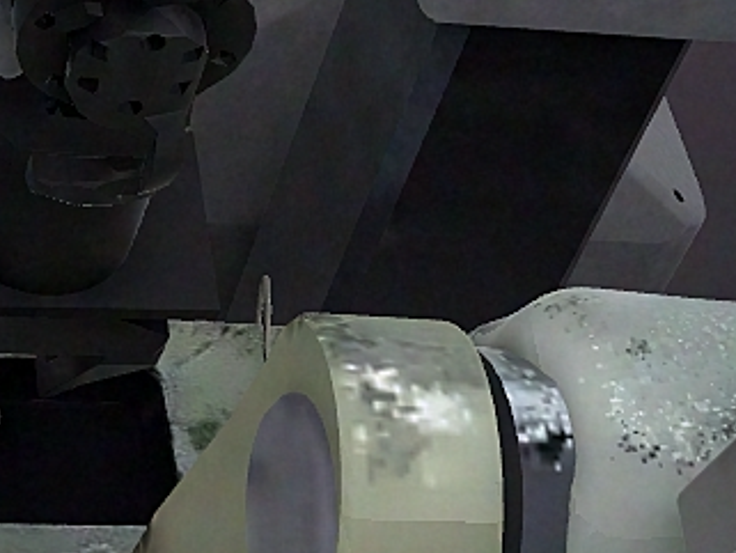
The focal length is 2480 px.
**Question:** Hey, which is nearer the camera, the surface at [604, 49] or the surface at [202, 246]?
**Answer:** surface at [202, 246]

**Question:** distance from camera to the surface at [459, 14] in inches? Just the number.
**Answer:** 41.6

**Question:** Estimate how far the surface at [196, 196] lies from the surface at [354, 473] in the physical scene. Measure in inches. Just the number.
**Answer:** 8.1

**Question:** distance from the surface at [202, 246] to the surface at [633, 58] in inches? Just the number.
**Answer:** 16.8

